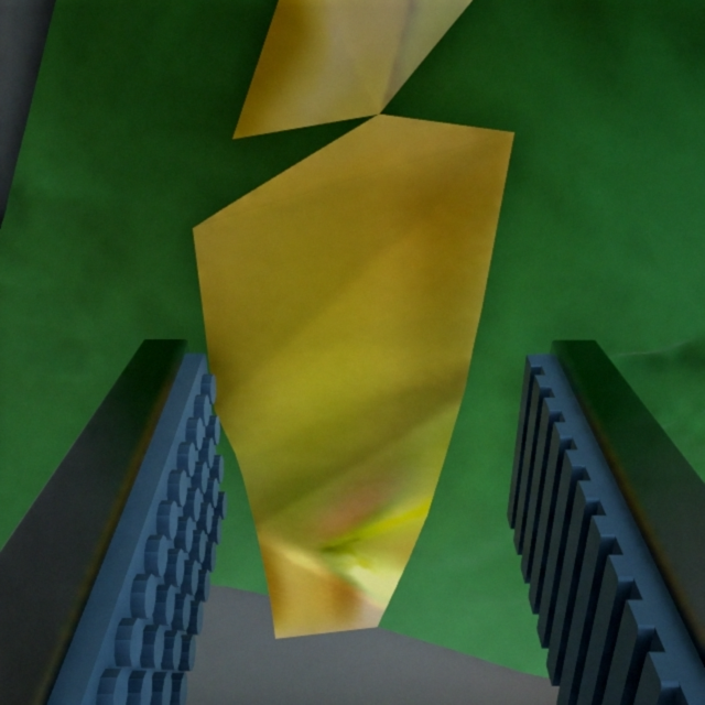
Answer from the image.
The spot at <94, 296> lies at roughly 11.3 cm from the camera.
In this photo, of the spot at <659, 489> and the spot at <696, 198>, the one closer to the camera is the spot at <659, 489>.
Judging by eye, the spot at <531, 41> is 8.2 cm from the camera.
Straight-line distance, the spot at <659, 489> to the spot at <696, 198>: 4.9 cm.
